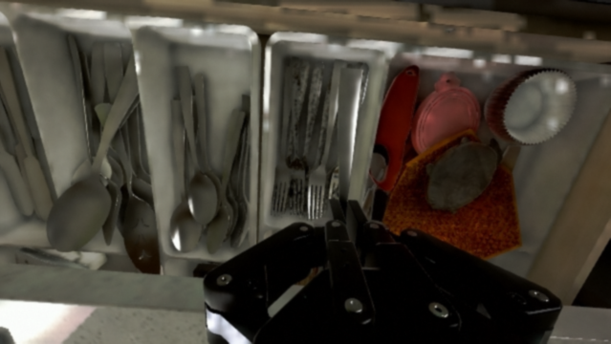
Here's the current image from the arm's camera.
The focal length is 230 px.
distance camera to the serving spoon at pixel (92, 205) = 29 centimeters.
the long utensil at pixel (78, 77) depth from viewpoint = 26 centimeters.
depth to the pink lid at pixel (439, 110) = 26 centimeters.
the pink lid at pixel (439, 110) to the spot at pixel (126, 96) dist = 36 centimeters.
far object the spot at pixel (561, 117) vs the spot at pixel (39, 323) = The spot at pixel (561, 117).
